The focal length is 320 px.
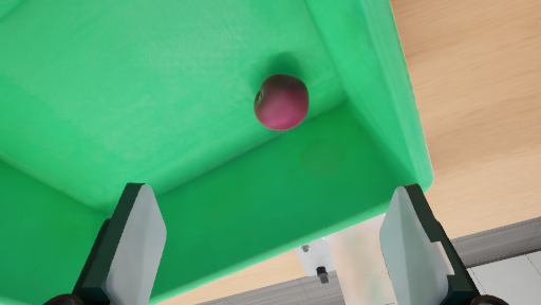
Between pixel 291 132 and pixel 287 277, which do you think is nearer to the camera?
pixel 291 132

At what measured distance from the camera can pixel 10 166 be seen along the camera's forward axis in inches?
13.66

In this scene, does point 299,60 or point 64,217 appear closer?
point 299,60

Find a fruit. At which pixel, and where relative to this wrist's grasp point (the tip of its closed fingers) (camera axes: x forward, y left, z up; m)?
(274, 108), offset (0.151, -0.002, 0.052)

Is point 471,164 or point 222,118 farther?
point 471,164

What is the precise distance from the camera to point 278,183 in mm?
339

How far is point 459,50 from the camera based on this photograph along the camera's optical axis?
33.4 centimetres

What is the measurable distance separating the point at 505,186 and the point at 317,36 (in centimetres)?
45.0

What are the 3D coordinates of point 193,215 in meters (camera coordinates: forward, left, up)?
(0.374, 0.090, -0.074)

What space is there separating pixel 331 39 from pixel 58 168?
1.078 ft

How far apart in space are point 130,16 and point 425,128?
13.95 inches

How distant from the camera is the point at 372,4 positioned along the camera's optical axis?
0.497 feet

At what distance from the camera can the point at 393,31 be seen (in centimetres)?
16.3

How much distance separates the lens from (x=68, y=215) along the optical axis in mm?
385

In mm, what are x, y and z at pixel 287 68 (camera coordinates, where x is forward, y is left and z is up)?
(312, -17, 82)

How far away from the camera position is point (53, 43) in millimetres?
266

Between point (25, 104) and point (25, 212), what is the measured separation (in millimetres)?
123

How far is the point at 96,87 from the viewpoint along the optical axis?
29.9 centimetres
